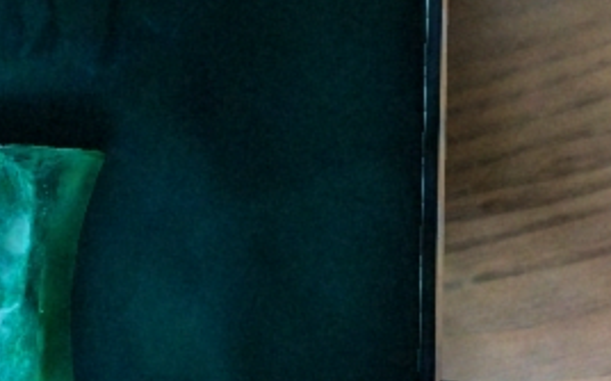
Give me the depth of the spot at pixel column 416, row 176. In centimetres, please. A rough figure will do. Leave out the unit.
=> 12
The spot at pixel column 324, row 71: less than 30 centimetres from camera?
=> Yes.
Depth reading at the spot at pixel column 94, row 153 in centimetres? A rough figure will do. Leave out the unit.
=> 13
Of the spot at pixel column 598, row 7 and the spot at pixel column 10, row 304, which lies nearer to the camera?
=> spot at pixel column 10, row 304
